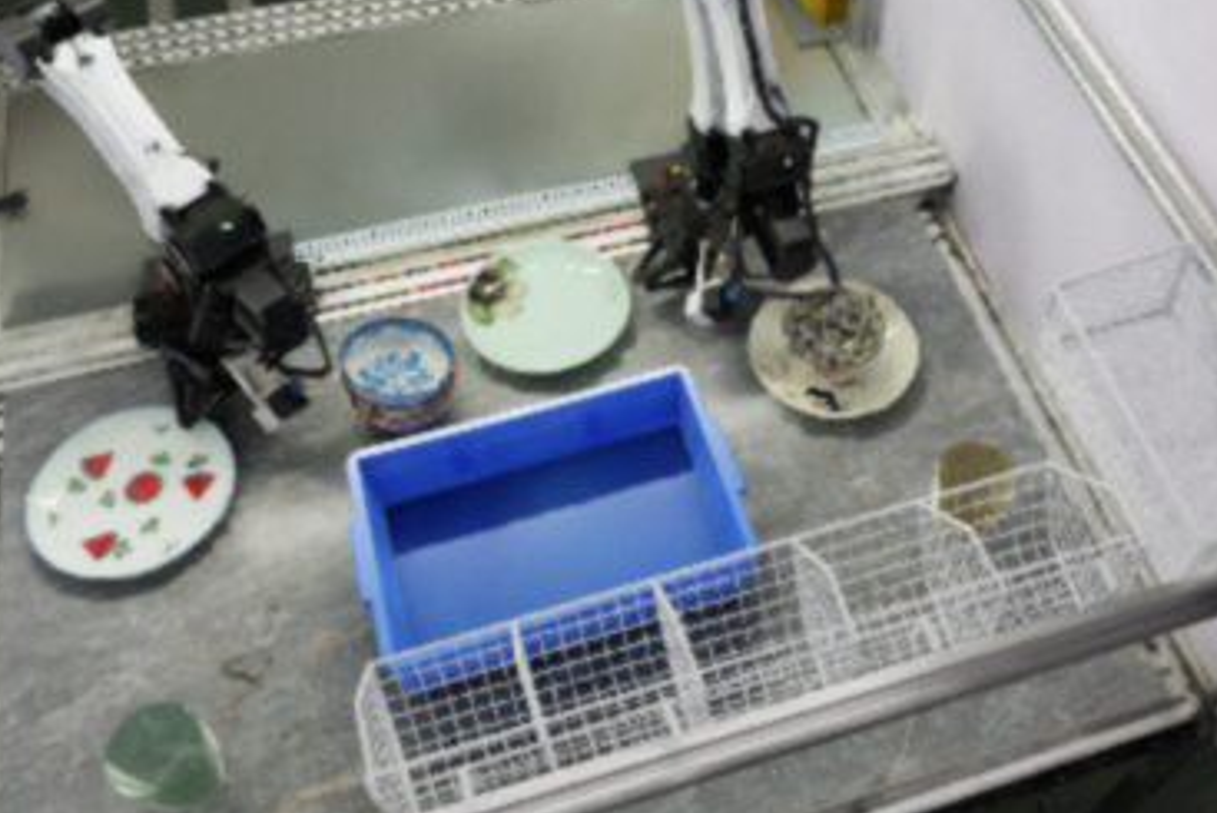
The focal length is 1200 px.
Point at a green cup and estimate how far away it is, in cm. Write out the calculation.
Location: (144, 741)
Endpoints: (124, 720), (207, 803)
Span in pixels = √((207 − 124)² + (803 − 720)²) = 117 px
True span ≈ 10.6 cm
Distance from the camera = focal length × true span / span in pixels = 1200 × 10.6 / 117 = 108.7 cm
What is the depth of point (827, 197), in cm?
157.8
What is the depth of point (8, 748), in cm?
111.9
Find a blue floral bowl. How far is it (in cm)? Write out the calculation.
Location: (419, 356)
Endpoints: (339, 361), (453, 361)
Span in pixels = 453 − 339 = 114 px
True span ≈ 11.7 cm
Distance from the camera = focal length × true span / span in pixels = 1200 × 11.7 / 114 = 123.2 cm
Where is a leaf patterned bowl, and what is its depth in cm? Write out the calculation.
Location: (840, 320)
Endpoints: (789, 345), (885, 324)
Span in pixels = √((885 − 789)² + (345 − 324)²) = 98 px
True span ≈ 11.4 cm
Distance from the camera = focal length × true span / span in pixels = 1200 × 11.4 / 98 = 139.6 cm
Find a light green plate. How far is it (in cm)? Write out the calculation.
Location: (565, 296)
Endpoints: (460, 306), (630, 306)
Span in pixels = 630 − 460 = 170 px
True span ≈ 19.9 cm
Distance from the camera = focal length × true span / span in pixels = 1200 × 19.9 / 170 = 140.5 cm
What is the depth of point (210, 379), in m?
1.258
